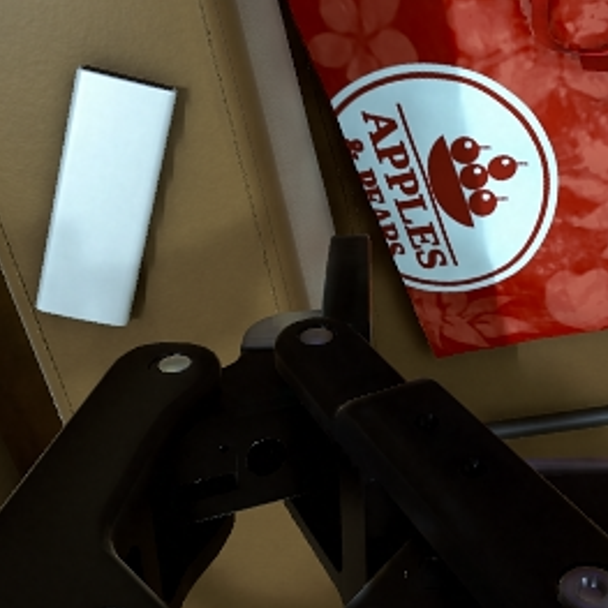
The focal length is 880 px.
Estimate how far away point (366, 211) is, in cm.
59.6
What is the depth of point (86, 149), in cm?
29.6
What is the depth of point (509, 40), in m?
0.51
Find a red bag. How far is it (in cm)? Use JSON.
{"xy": [500, 109], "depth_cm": 52.4}
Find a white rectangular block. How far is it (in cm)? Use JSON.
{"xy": [91, 250], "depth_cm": 30.9}
